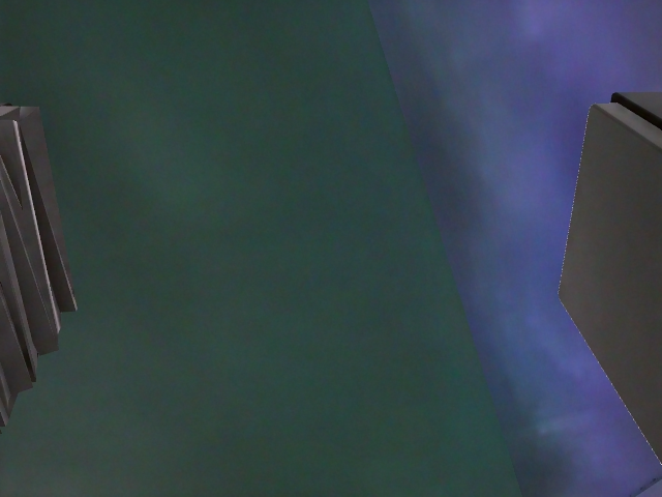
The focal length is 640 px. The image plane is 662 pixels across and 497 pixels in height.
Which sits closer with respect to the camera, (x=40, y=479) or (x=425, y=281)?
(x=425, y=281)

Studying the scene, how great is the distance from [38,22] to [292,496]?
0.142 meters

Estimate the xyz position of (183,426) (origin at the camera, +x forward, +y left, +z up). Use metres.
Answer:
(0.171, 0.039, -0.047)

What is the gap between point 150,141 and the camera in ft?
0.409

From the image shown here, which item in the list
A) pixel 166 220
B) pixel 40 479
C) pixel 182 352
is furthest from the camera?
pixel 40 479

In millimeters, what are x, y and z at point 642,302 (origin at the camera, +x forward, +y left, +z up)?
(64, -31, -5)

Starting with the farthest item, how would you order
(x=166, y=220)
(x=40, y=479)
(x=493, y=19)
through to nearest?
(x=40, y=479)
(x=166, y=220)
(x=493, y=19)

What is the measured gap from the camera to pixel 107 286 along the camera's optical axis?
0.473 feet

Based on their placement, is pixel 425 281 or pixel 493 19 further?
pixel 425 281

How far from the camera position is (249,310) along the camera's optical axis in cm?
14.9

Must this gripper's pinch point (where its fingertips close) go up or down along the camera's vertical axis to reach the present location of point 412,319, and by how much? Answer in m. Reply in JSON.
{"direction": "down", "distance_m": 0.022}

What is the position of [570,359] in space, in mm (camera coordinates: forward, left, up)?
(160, -59, -28)

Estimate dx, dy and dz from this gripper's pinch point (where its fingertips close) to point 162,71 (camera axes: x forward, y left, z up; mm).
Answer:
(34, 28, 27)

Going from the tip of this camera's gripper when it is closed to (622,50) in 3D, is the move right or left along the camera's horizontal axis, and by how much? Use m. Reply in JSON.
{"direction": "right", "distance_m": 0.055}

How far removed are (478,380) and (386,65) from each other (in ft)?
0.281

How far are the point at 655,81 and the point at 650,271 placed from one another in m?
0.072

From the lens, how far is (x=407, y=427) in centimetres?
17.3

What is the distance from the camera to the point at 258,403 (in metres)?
0.167

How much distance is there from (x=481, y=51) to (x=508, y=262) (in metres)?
0.048

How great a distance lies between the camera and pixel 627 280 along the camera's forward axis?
0.221 ft

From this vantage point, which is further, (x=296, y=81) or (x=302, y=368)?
(x=302, y=368)

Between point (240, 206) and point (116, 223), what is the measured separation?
0.026 metres

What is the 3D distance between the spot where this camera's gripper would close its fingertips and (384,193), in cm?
5.2

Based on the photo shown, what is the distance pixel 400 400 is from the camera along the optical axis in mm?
167

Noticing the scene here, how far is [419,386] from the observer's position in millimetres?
164

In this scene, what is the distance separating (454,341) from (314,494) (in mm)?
69

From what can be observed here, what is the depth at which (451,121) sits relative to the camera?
0.405 ft
